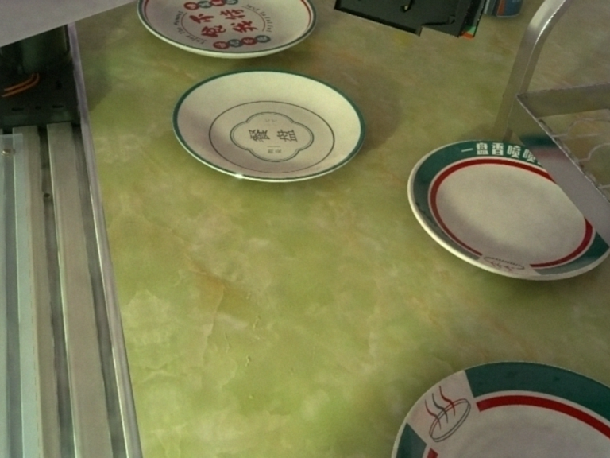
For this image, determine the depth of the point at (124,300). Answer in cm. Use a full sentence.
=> The camera depth at the point at (124,300) is 56.0 cm.
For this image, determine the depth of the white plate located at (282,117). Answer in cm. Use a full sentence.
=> From the look of it, the white plate located at (282,117) is 74.0 cm from the camera.
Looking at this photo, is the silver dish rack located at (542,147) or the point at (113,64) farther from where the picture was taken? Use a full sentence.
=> As for the silver dish rack located at (542,147) and the point at (113,64), the farther away is the point at (113,64).
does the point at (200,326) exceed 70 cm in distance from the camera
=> No.
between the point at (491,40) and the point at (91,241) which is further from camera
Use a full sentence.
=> Between the point at (91,241) and the point at (491,40), the one that lies farther from the camera is the point at (491,40).
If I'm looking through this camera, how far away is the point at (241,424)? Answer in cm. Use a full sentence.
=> The distance between the lens and the point at (241,424) is 49.1 cm.
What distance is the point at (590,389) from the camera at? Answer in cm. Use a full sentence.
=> The camera sees the point at (590,389) at a depth of 50.8 cm.
